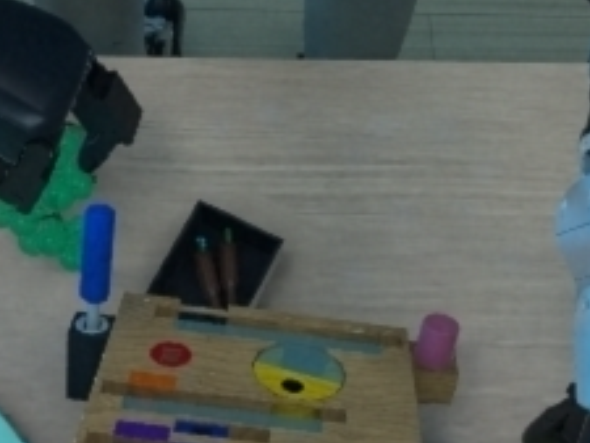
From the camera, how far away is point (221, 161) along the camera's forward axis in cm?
66.0

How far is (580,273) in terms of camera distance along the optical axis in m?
0.451

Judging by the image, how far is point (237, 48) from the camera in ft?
4.908

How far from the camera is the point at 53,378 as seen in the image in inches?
23.23

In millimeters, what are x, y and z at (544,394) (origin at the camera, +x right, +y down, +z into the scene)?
(161, 112, 615)

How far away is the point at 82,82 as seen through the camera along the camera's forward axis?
0.541 metres

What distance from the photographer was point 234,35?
150.5cm

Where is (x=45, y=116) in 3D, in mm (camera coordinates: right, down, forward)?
(-126, -52, 496)

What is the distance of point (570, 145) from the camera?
0.691 m

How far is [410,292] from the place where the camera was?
635 mm

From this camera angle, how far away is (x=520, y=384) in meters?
0.616
